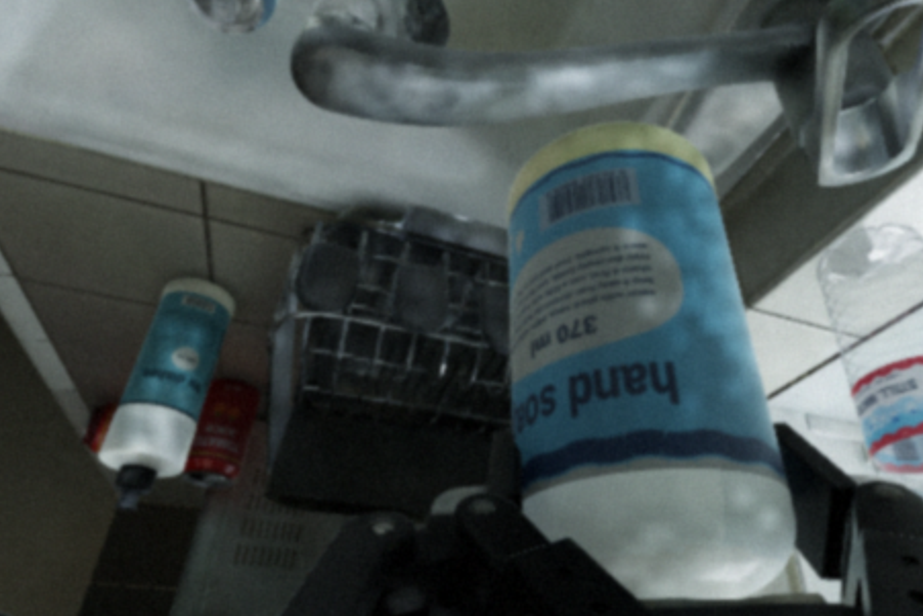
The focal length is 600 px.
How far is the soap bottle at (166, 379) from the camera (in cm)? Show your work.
Real size ≈ 17.6 cm
Endpoints: (140, 464), (199, 278)
Size in pixels = √((199 - 140)² + (464 - 278)²) = 195 px
Distance = focal length · real size / size in pixels = 600 · 17.6 / 195 = 54.2 cm
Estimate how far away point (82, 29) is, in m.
0.44
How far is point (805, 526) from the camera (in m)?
0.13
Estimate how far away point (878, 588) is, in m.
0.08
